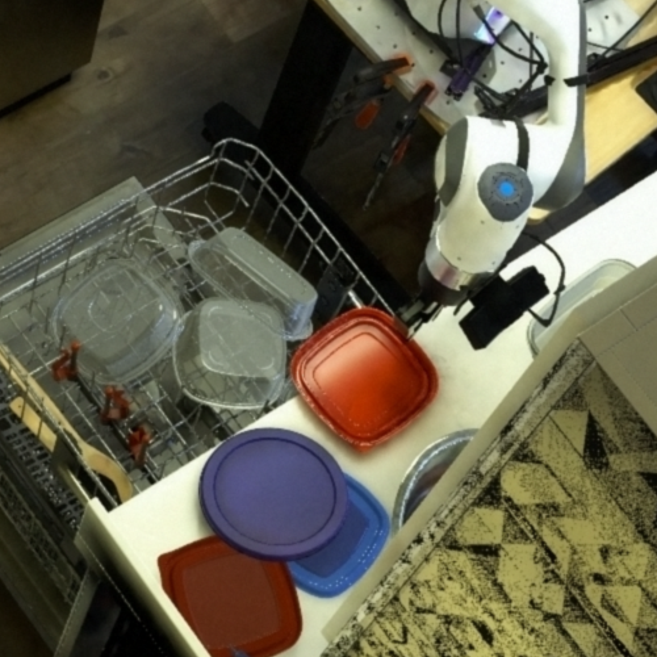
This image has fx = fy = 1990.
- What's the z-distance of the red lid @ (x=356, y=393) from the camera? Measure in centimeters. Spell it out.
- Two hundred sixty centimetres
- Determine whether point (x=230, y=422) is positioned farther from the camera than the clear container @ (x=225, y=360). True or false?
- True
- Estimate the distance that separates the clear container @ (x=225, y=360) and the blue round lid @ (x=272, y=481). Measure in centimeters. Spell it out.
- Forty-two centimetres
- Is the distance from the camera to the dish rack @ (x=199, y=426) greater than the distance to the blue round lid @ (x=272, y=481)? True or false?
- True
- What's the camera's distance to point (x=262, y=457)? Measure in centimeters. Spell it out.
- Two hundred fifty-two centimetres
